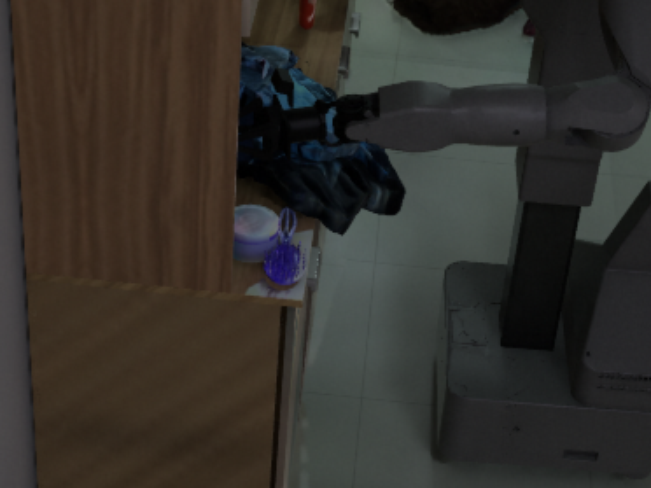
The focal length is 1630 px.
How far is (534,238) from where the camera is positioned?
350.2 cm

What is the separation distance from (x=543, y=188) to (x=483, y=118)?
2.510ft

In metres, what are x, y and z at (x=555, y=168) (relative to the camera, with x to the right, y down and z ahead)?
(0.478, -0.156, 3.366)

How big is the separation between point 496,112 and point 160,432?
2.849 feet

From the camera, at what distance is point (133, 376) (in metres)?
2.904

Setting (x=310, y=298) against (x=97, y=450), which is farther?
(x=310, y=298)

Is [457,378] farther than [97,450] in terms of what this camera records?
Yes

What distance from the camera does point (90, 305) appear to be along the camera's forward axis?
281.4cm

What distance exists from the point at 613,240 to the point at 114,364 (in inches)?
48.70

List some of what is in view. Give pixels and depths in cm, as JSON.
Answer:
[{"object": "purple hairbrush", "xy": [279, 261], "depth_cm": 282.8}]

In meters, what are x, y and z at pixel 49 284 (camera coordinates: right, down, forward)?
(-0.471, 0.069, 2.794)

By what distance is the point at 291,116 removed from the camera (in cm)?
266.6

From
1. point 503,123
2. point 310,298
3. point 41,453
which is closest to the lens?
point 503,123

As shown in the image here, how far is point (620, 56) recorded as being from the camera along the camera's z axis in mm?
2728

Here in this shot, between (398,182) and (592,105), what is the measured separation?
0.631m

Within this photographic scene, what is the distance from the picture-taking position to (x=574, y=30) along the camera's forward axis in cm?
316.1

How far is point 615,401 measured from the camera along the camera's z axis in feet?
11.565

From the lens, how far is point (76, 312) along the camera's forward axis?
2.826 m
